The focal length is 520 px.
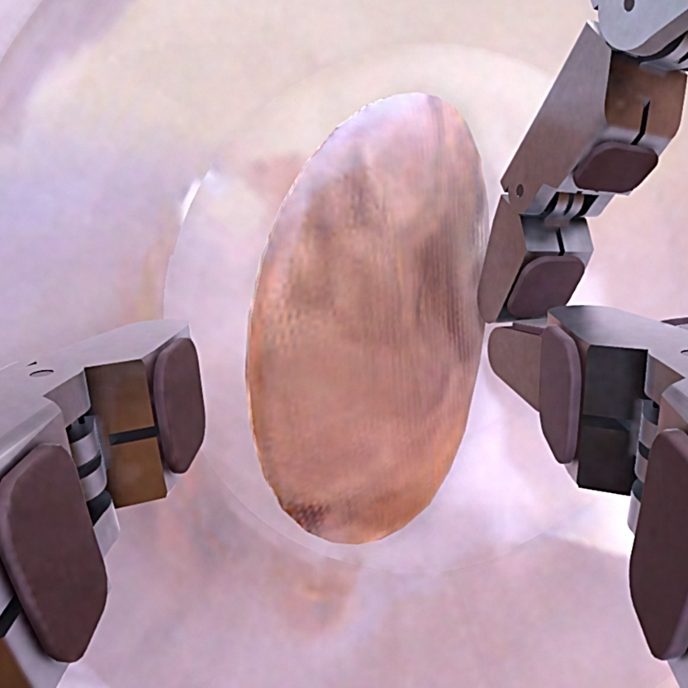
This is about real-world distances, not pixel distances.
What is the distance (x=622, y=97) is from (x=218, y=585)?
210 mm

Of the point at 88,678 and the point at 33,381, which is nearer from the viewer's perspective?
the point at 33,381

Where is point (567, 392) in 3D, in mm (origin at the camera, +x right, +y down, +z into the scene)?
(47, 11, 103)

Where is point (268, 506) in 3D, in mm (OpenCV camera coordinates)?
(-33, 69, 210)

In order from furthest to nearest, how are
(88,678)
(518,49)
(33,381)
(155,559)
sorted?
(518,49)
(155,559)
(88,678)
(33,381)

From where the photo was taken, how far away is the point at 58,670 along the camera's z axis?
5.5cm

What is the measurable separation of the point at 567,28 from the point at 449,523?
225mm

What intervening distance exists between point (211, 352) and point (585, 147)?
0.16m

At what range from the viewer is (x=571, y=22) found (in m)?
0.16

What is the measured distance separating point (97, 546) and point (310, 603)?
0.14 m

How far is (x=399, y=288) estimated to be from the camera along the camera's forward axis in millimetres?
172

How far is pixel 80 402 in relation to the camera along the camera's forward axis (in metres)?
0.09

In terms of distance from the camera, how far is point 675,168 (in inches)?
7.37

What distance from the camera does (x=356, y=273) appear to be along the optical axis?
156 millimetres

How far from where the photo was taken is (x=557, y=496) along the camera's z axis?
0.764 feet

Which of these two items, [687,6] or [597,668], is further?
[597,668]

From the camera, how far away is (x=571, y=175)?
0.15 m

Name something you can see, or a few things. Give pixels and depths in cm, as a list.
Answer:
- brown mottled oval disc (352, 253): 15.4 cm
